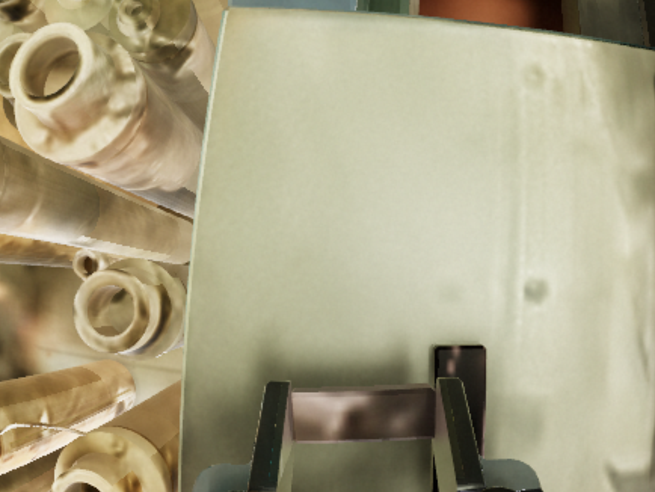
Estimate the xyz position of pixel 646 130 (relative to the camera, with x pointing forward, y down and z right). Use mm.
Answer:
(187, -43, 125)

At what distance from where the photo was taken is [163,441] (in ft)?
1.772

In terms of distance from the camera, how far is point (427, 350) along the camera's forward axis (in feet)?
0.601

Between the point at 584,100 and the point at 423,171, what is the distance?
71 mm

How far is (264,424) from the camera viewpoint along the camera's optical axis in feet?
0.402

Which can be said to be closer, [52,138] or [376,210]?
[376,210]

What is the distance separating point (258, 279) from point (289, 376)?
0.035 m

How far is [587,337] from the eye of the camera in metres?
0.181

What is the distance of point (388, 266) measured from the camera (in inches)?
7.32

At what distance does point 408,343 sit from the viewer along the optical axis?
184 millimetres

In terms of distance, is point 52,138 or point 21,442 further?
point 21,442

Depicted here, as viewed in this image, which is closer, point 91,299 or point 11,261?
point 91,299

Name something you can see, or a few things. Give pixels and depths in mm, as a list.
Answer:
- small rectangular block (314,414): 138 mm

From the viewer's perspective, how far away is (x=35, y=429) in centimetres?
65.6

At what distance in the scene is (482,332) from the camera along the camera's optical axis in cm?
18.3

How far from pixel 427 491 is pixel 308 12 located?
0.593 ft

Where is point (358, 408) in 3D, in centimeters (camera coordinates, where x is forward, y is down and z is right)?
(13.8, 4.2, 0.8)

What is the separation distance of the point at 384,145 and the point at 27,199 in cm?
41.3
